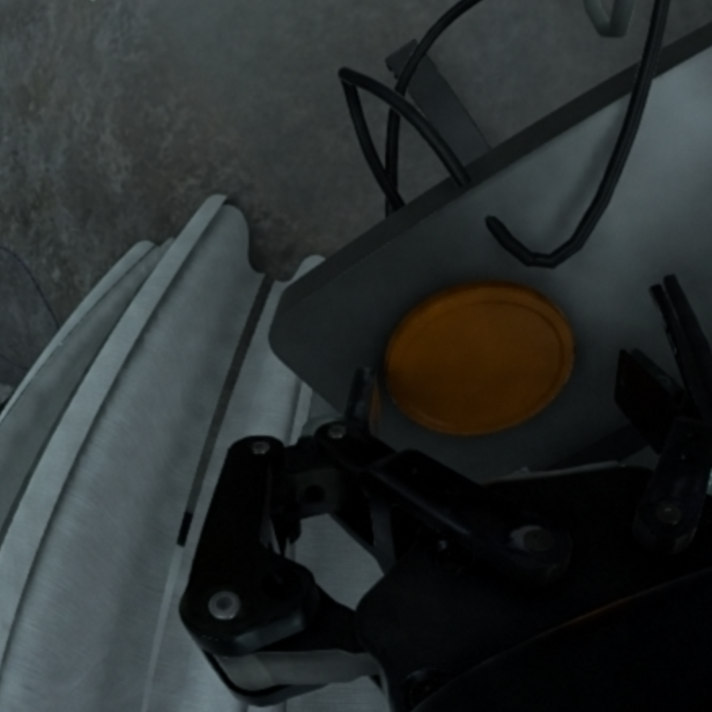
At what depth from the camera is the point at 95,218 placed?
1.022m

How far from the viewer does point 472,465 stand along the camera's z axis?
20.6 centimetres

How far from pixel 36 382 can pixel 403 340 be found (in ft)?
2.206

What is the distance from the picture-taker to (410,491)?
0.279 ft

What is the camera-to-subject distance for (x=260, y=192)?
977 millimetres

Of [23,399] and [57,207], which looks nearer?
[23,399]

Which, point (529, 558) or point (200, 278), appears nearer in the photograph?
point (529, 558)

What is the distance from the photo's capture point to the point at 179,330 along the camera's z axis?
0.677 meters

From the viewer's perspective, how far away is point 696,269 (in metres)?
0.137

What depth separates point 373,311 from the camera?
15.5 cm

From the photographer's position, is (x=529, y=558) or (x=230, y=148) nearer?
(x=529, y=558)

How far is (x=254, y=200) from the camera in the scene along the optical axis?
0.990m

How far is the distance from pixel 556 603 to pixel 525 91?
99.2cm

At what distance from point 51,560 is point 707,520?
497 mm

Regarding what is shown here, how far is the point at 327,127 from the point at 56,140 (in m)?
0.672

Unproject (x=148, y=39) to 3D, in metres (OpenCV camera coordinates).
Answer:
(-0.458, -0.631, 0.766)

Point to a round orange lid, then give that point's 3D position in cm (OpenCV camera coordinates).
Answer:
(436, 368), at (2.8, 0.4, 16.2)

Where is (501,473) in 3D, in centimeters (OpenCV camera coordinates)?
(6.7, 5.7, 21.1)
